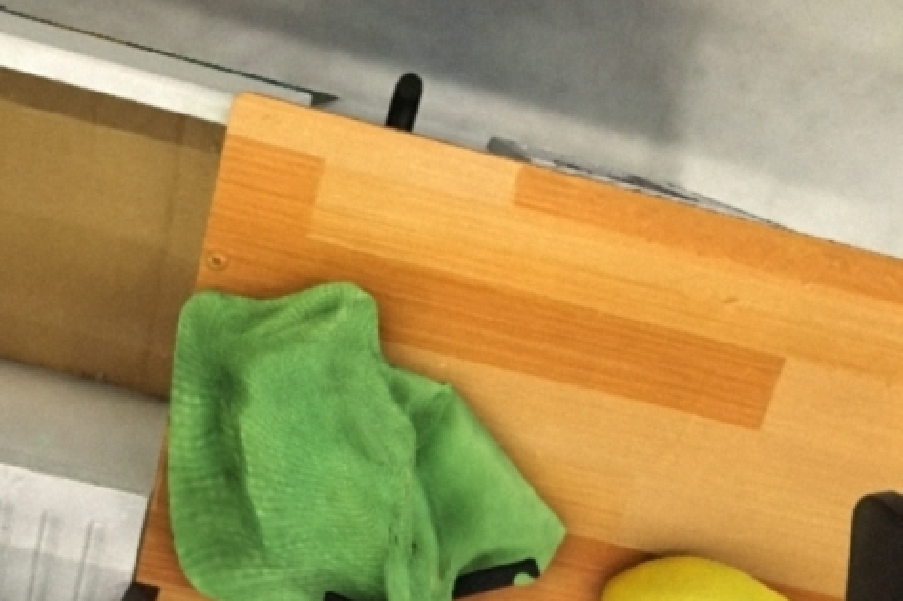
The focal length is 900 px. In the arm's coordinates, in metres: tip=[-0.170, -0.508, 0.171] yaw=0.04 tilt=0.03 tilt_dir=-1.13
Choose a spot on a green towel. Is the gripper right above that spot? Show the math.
Green towel: at (310, 451)
Going straight down, the gripper lands at: (397, 208)
Offset right in the image ≈ -0.031 m
Offset up in the image ≈ -0.081 m
Image right, in the arm's axes = (cos(yaw), sin(yaw)) = (cos(0.04), sin(0.04)) = (0.999, 0.040)
Image up, in the arm's axes = (-sin(yaw), cos(yaw)) = (-0.040, 0.999)
Move = offset right * image right + offset up * image up = -0.031 * (0.999, 0.040) + (-0.081) * (-0.040, 0.999) = (-0.028, -0.082) m
New position = tip + move = (-0.170, -0.508) + (-0.028, -0.082) = (-0.198, -0.590) m
Distance to move = sqrt((-0.028)^2 + (-0.082)^2) = 0.087 m
Lined up (within 0.02 m)? 0.087 >= 0.02, so no
